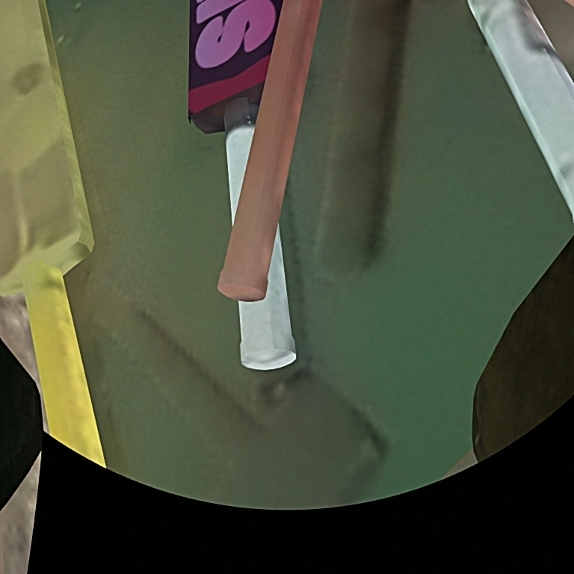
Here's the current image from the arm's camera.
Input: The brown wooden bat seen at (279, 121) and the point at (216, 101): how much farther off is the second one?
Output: 7.8 centimetres
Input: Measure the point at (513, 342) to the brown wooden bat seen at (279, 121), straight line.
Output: 36.6 centimetres
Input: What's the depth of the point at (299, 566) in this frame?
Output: 1.7 centimetres
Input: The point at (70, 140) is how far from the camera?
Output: 65.2 centimetres
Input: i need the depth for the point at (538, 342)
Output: 7.4 centimetres
